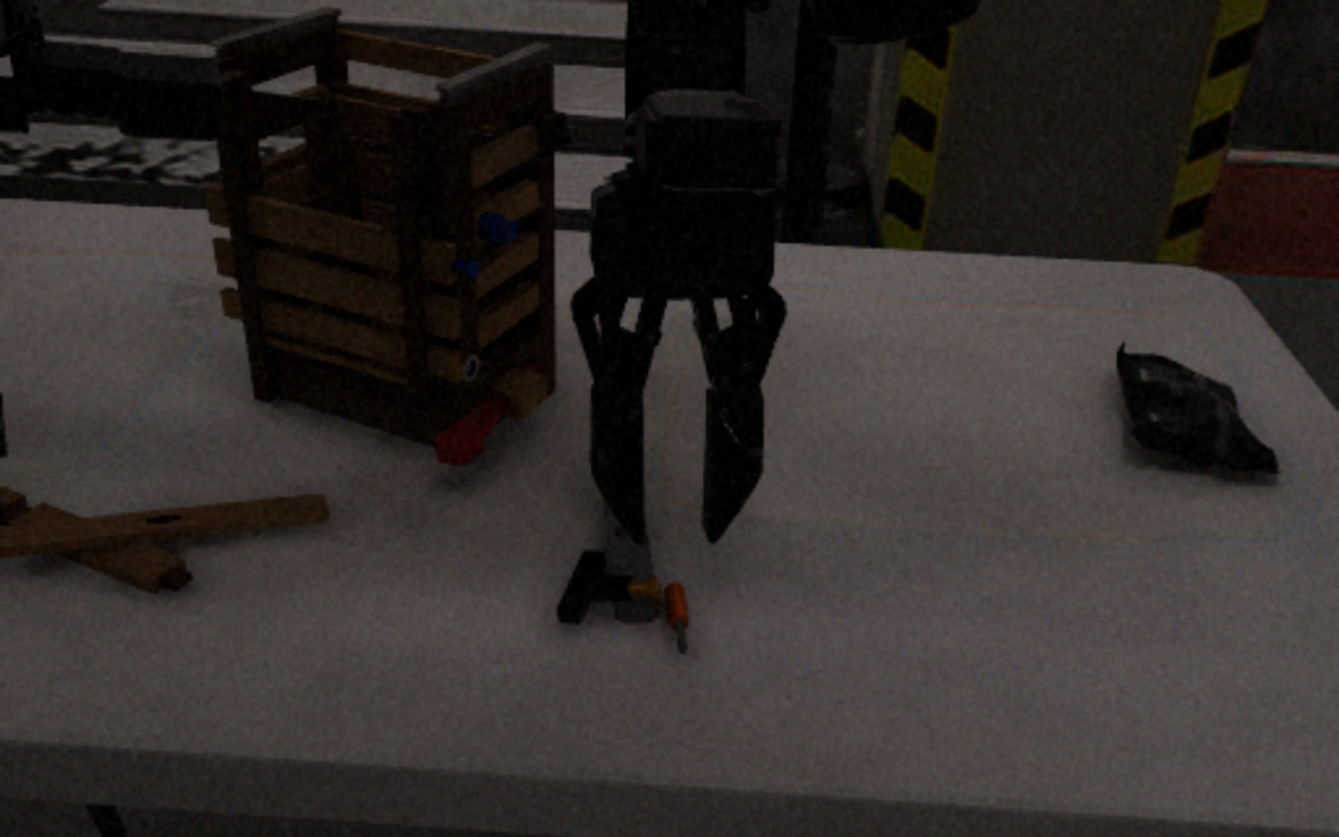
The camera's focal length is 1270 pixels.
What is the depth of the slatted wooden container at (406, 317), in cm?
74.8
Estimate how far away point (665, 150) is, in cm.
44.3
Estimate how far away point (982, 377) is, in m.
0.862
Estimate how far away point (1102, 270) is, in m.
1.029
